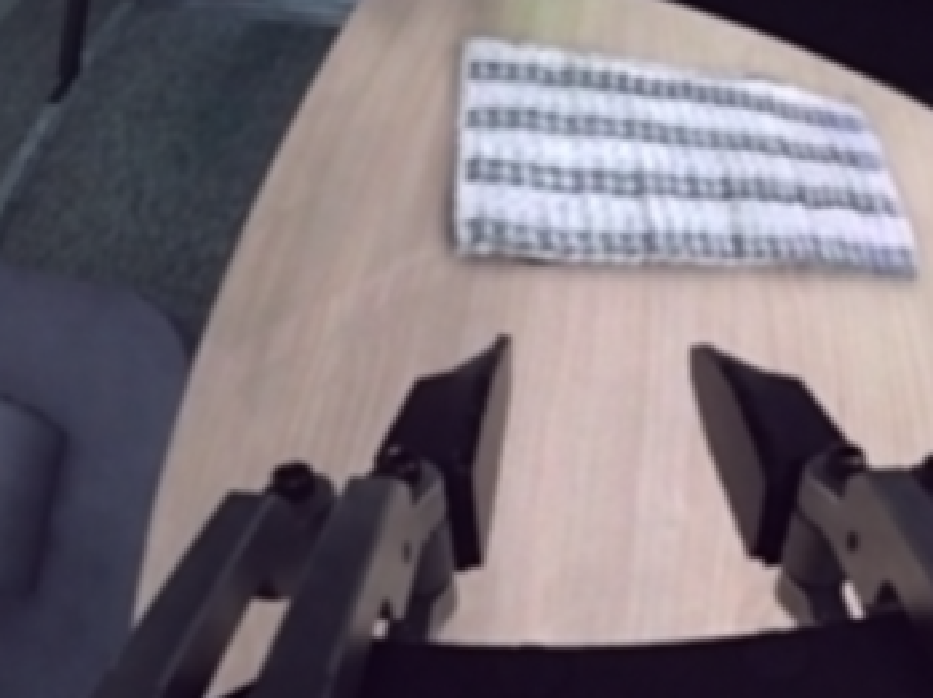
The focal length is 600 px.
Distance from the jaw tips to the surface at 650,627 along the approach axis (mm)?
34mm

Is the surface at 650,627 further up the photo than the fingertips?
no

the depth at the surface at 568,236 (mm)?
266mm

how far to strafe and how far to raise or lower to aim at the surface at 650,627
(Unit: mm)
27mm right; 131mm down

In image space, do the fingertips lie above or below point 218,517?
above

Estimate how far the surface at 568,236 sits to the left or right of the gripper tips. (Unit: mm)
8mm left

